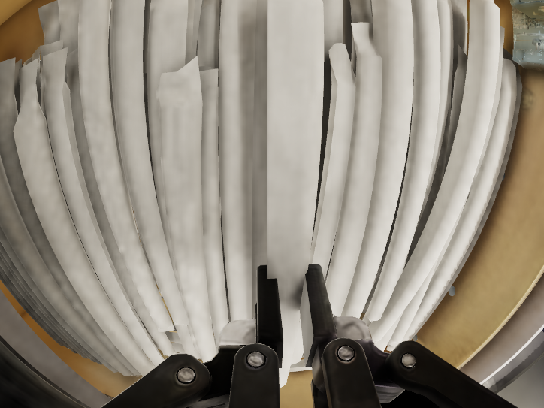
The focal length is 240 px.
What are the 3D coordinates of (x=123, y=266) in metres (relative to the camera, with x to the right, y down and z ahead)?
(-0.077, 0.033, 0.105)

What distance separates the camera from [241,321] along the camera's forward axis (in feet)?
0.230

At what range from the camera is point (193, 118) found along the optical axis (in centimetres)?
7.3

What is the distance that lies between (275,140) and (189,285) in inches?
3.16

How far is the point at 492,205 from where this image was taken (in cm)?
9.9

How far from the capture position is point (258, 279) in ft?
0.279

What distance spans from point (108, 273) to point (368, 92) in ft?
0.451

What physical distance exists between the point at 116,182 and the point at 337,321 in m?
0.092

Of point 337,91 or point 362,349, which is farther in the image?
point 337,91

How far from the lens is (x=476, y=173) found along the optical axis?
9.6 centimetres

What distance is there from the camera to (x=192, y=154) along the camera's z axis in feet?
0.258

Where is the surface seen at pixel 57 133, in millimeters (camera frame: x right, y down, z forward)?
(-78, -26, 59)

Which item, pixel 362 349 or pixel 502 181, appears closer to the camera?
pixel 362 349

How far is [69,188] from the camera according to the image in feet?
0.230

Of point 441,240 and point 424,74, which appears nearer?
point 424,74

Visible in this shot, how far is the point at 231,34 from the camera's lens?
71mm

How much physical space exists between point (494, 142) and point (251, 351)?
0.470ft

